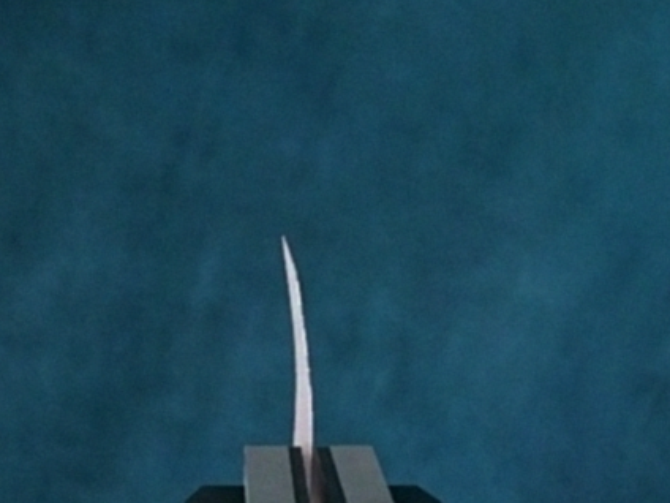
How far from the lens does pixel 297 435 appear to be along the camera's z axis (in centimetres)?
20.8

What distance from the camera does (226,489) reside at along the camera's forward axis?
191 millimetres

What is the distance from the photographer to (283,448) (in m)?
0.193

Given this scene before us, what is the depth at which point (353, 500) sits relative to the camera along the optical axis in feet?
0.586
